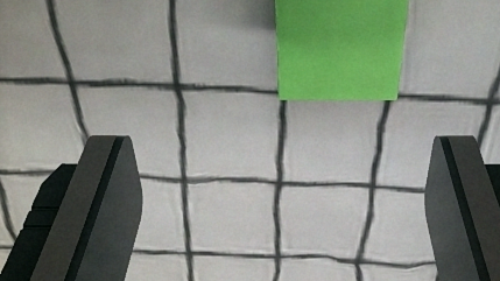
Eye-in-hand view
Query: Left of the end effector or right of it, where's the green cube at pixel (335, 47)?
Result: Right.
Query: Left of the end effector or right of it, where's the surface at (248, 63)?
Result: Left.
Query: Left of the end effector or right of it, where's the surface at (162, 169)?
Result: Left.
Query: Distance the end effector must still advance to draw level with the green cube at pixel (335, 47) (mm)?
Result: 55mm.
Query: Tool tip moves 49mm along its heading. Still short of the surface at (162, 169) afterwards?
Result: Yep.
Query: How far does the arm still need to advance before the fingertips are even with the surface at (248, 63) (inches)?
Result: 3.6in.
